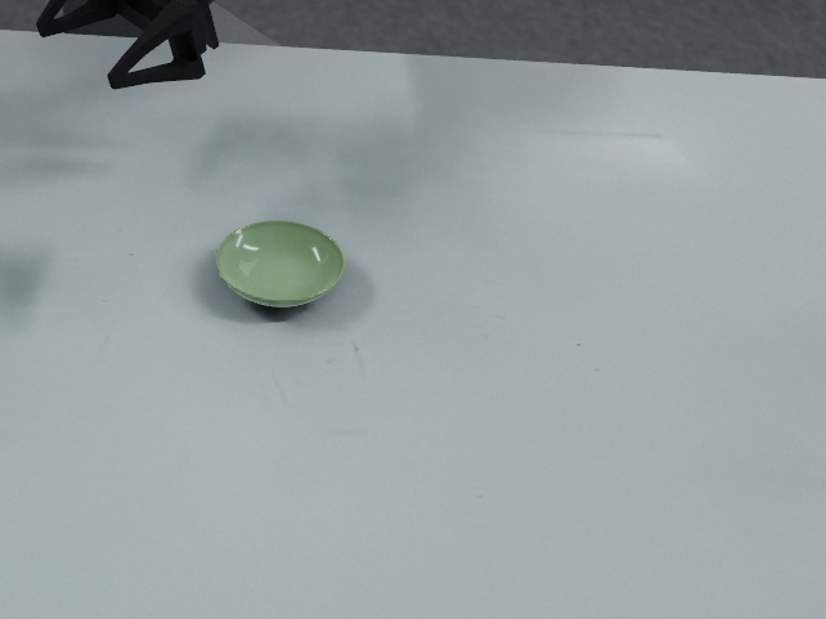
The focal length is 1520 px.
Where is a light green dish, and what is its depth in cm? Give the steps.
Pixel: (306, 267)
Endpoints: (214, 263), (344, 263)
Size in pixels = 344 - 214 = 130 px
Actual size ~ 10.1 cm
Depth = focal length * actual size / size in pixels = 1520 * 10.1 / 130 = 118.1 cm
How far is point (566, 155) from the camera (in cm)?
134.9
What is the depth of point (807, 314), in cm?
121.1
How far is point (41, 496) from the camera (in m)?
1.02
